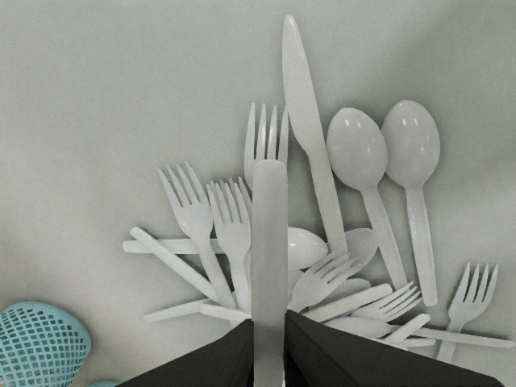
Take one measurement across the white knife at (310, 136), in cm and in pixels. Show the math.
Real size ≈ 1.5 cm
Edges: (297, 140), (323, 134)
Size in the image = √((323 - 297)² + (140 - 134)²) = 27 px
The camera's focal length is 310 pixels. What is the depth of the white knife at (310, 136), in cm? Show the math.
Depth = focal length · real size / size in the image = 310 · 1.5 / 27 = 17.2 cm
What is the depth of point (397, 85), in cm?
16.9
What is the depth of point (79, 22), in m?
0.17
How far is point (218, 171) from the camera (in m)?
0.20
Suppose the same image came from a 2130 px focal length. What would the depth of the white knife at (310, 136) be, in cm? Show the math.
Depth = focal length · real size / size in the image = 2130 · 1.5 / 27 = 118.3 cm
